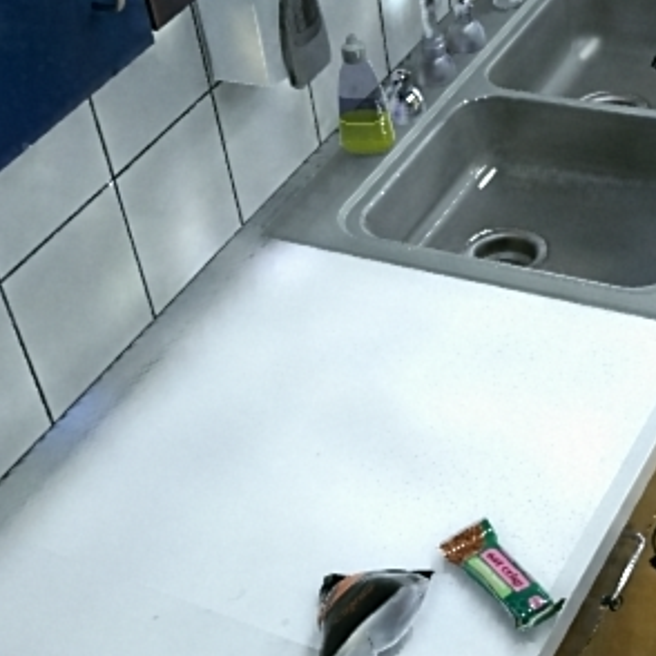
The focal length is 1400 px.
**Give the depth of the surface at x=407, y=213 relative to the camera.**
192 cm.

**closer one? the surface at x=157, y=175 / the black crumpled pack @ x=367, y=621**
The black crumpled pack @ x=367, y=621.

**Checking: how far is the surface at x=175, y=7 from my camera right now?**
101 cm.

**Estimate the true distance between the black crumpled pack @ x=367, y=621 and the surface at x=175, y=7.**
53 cm.

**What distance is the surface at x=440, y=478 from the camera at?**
142 cm.

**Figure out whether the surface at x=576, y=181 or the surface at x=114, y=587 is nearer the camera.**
The surface at x=114, y=587.

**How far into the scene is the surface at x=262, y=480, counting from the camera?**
146 cm.

